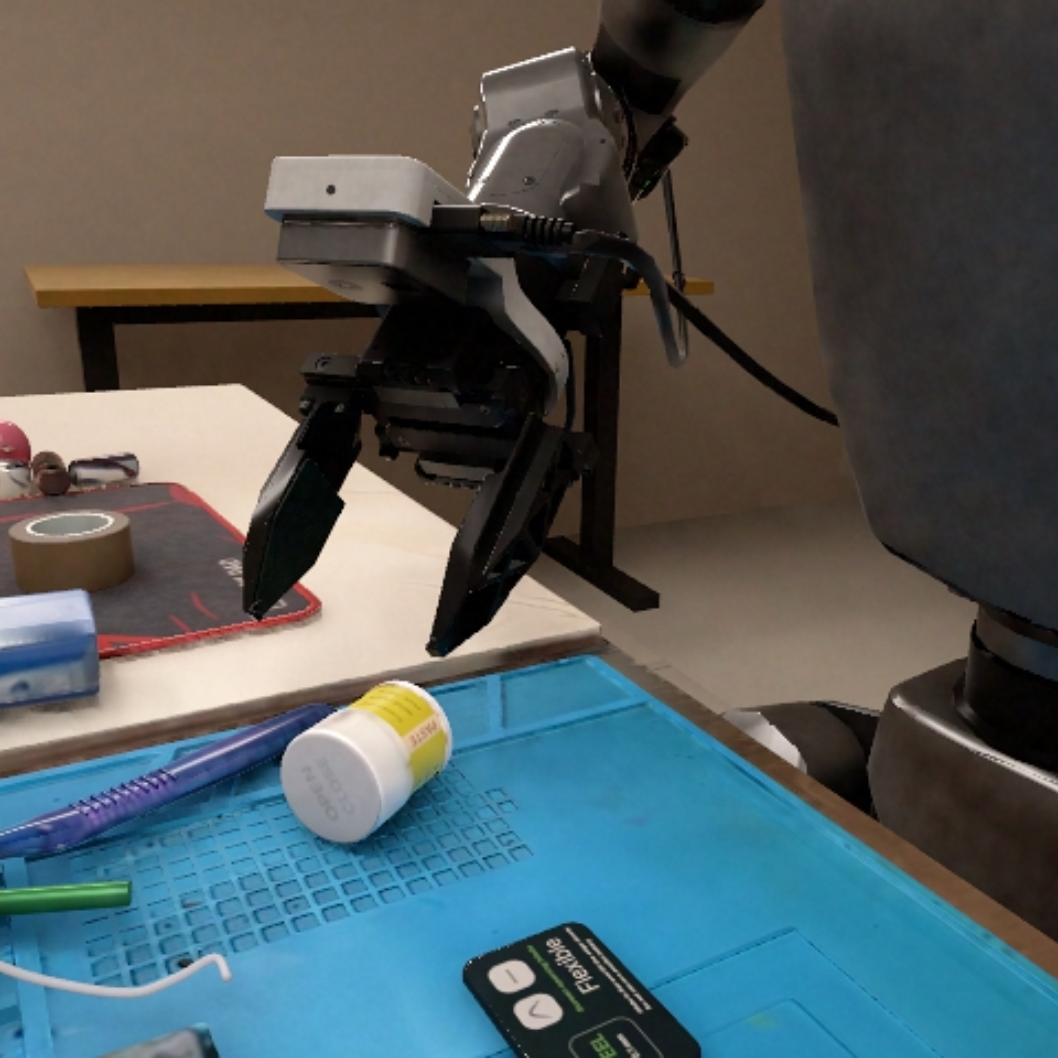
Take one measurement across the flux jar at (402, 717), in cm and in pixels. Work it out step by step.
Actual span ≈ 3.3 cm
Edge pixels: (379, 684), (440, 772)
Span in the image = √((440 − 379)² + (772 − 684)²) = 107 px
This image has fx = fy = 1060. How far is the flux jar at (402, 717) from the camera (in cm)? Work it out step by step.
Depth = focal length × actual span ÷ span in the image = 1060 × 3.3 ÷ 107 = 32.7 cm
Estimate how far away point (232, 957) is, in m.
0.259
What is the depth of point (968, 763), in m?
0.383
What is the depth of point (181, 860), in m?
0.297
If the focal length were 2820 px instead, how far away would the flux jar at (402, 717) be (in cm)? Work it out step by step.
Depth = focal length × actual span ÷ span in the image = 2820 × 3.3 ÷ 107 = 87.0 cm
